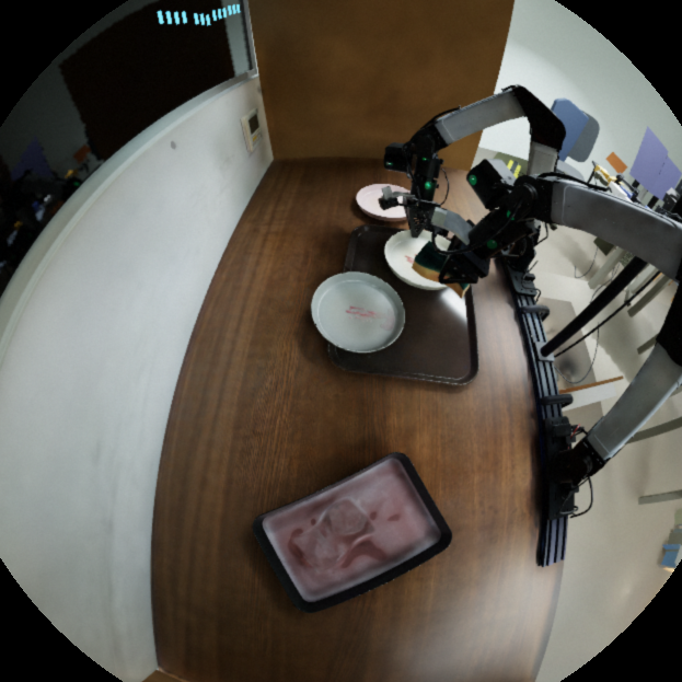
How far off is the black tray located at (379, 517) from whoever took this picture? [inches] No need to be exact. about 15 inches
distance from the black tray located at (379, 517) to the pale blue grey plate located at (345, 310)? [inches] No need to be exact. about 15 inches
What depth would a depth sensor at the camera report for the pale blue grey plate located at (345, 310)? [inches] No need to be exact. about 22 inches
